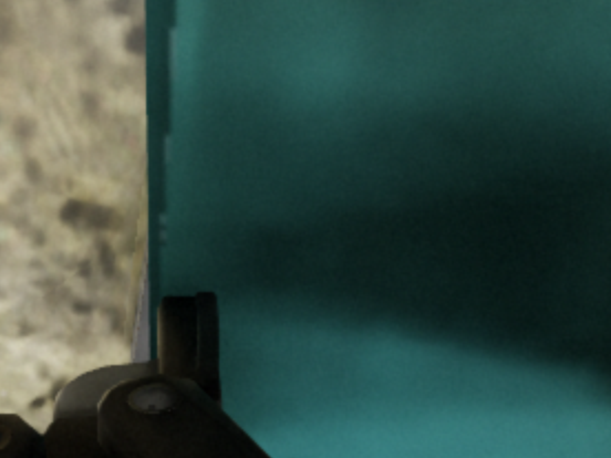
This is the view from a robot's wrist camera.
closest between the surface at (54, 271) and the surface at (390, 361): surface at (390, 361)
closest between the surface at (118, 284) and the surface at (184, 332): surface at (184, 332)
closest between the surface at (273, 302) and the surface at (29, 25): surface at (273, 302)
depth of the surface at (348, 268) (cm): 15
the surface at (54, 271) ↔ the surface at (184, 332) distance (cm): 10
